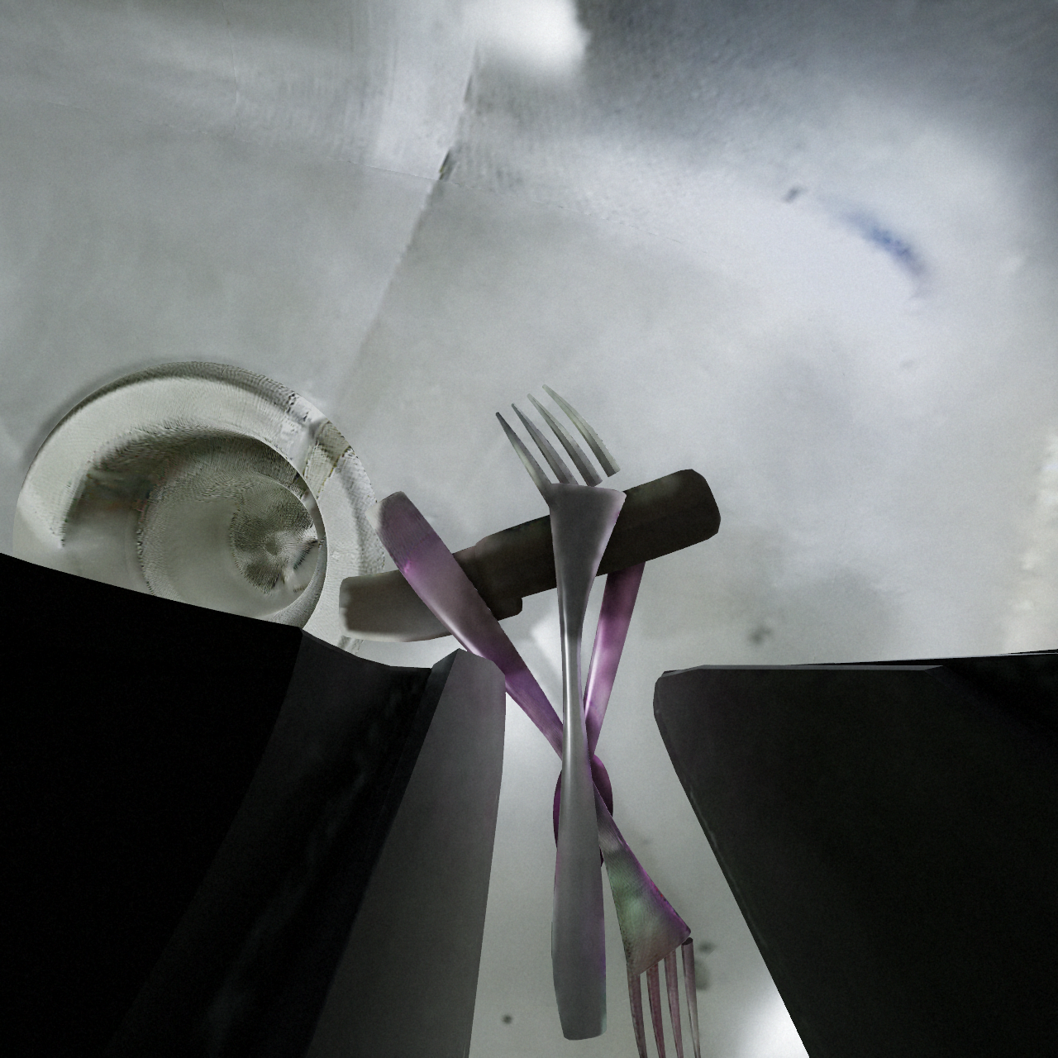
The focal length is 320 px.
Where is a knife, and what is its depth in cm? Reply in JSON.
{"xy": [668, 516], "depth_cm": 8.7}
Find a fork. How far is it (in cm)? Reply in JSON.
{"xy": [472, 616], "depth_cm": 9.0}
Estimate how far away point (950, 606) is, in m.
0.090
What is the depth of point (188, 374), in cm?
10.4
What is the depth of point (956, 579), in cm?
9.0
